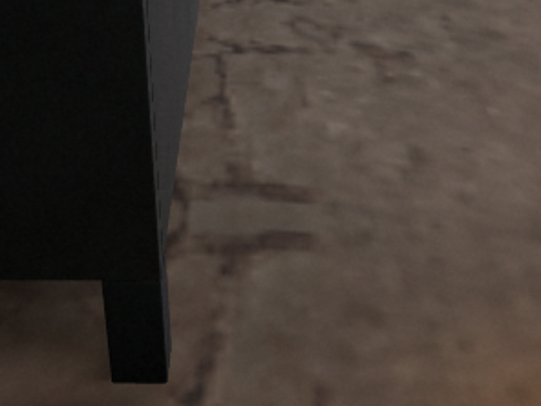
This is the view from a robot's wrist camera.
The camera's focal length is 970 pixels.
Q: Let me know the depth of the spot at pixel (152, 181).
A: 604 mm.
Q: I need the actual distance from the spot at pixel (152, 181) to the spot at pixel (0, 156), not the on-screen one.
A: 94 mm.
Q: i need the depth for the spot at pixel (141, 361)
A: 688 mm.
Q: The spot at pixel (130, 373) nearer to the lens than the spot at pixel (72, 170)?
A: No.
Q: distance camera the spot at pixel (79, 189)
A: 606 mm.
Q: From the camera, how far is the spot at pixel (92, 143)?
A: 588 mm.
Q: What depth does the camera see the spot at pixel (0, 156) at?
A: 592 mm.
